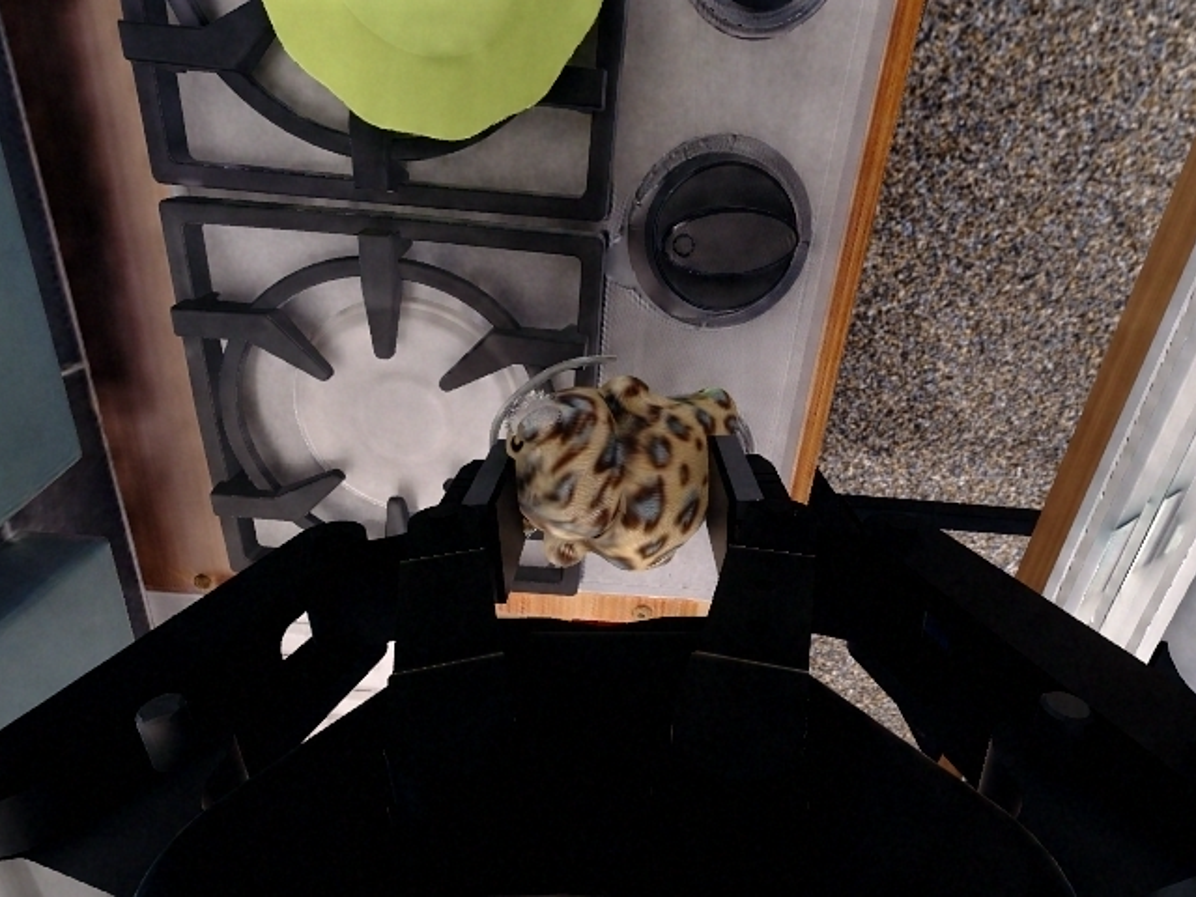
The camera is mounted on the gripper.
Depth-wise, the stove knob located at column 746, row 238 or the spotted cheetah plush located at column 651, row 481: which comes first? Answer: the spotted cheetah plush
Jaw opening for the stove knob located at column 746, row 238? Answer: 4.7 cm
